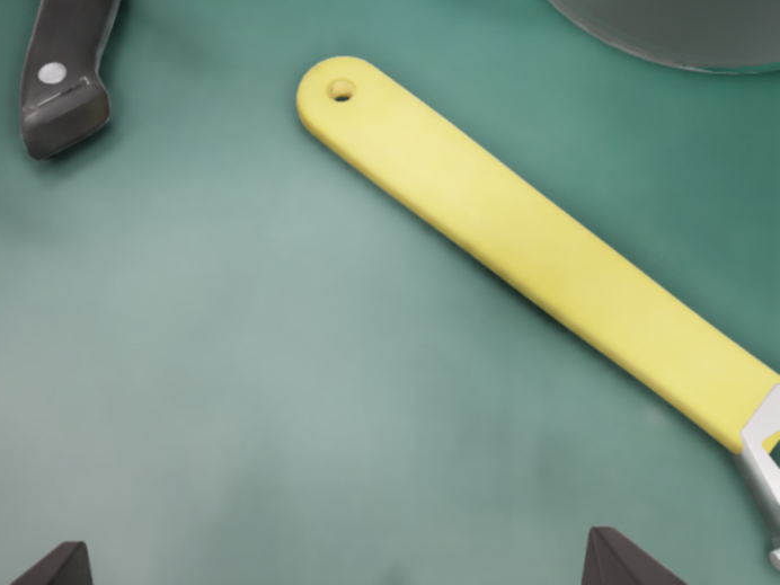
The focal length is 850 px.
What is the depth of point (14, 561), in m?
0.185
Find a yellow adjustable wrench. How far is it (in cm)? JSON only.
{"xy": [749, 398], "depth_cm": 19.0}
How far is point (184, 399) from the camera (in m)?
0.200
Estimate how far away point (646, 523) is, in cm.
18.8
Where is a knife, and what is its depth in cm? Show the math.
Location: (59, 85)
Edge pixels: (30, 42), (103, 50)
Span in pixels = √((103 − 30)² + (50 − 42)²) = 73 px
True span ≈ 1.9 cm
Depth = focal length × true span / span in pixels = 850 × 1.9 / 73 = 22.1 cm
